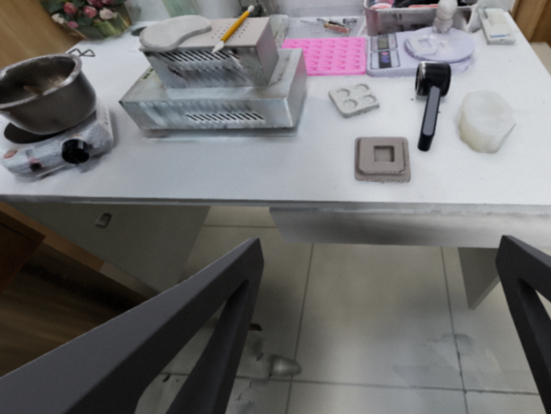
<question>Need to know the nearer one: the taupe square mold near (387, 158) or the clear tray near (313, 31).</question>
<answer>the taupe square mold</answer>
<question>Is the camera closer to the grey preheating machine near (263, 71) than to point (226, 399)? Yes or no?</question>
<answer>no</answer>
<question>Is the steel pot near (53, 70) located more distant from the camera compared to the translucent white mold near (486, 136)? Yes or no?</question>
<answer>yes</answer>
<question>Which is nearer in depth, the light grey square mold near (344, 101) or point (122, 385)?</question>
<answer>point (122, 385)</answer>
<question>How far away does point (151, 92) sit from the point where this was shot? Answer in millimeters.</question>
<answer>500 mm</answer>
<question>What's the distance to point (161, 72) from the camera position? Answer in millimeters.</question>
<answer>471 mm</answer>
